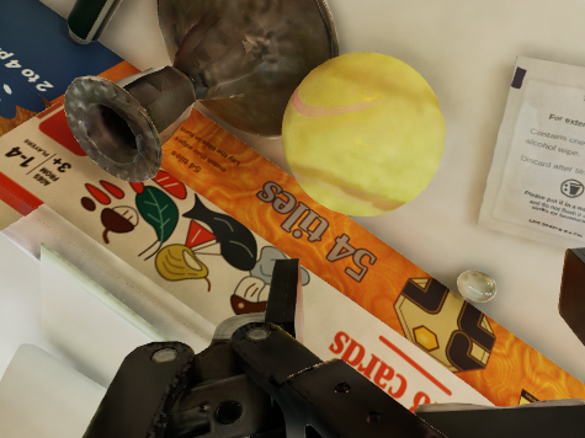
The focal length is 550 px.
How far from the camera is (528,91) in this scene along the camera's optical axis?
0.206 m

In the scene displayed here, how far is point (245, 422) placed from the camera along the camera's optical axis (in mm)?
115

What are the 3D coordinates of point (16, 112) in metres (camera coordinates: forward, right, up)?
(0.286, -0.137, 0.053)

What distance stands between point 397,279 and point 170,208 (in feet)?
0.380

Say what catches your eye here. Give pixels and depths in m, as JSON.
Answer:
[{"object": "white wipe packet", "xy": [557, 128], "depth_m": 0.207}, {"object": "dark candle holder", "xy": [213, 25], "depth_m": 0.232}, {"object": "yellow tennis ball", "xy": [366, 154], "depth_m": 0.190}]

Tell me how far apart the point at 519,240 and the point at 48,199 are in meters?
0.205

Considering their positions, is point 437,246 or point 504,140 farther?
point 437,246

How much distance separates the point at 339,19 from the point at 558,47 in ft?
0.284

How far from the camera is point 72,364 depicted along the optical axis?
0.888ft

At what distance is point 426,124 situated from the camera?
0.195m

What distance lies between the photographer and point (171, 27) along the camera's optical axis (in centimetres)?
26.3

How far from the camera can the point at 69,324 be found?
24.0 cm

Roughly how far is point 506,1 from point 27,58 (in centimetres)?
22.2

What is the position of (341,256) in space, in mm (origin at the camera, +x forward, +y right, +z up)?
(273, 25, -19)

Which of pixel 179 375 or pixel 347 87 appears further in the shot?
pixel 347 87

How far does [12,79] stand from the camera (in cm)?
27.1

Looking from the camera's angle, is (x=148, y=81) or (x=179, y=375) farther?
(x=148, y=81)

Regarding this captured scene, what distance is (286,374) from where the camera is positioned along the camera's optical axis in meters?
0.101
